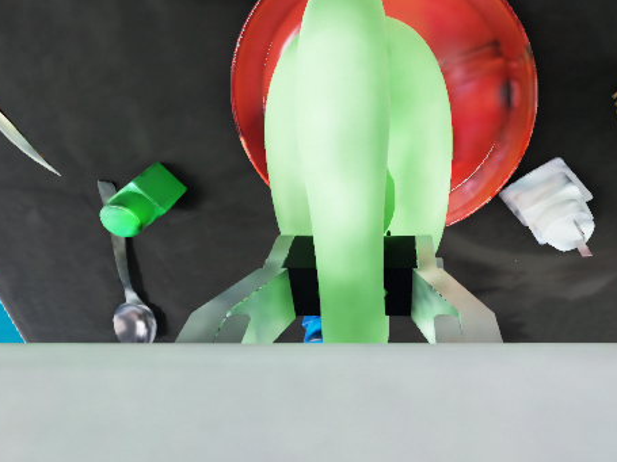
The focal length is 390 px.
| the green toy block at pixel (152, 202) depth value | 0.31 m |
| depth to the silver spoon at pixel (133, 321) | 0.45 m |
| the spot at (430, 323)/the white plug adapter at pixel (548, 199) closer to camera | The spot at (430, 323) |
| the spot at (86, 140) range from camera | 0.34 m |
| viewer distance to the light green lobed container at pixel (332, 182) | 0.08 m |
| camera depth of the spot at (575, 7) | 0.20 m |
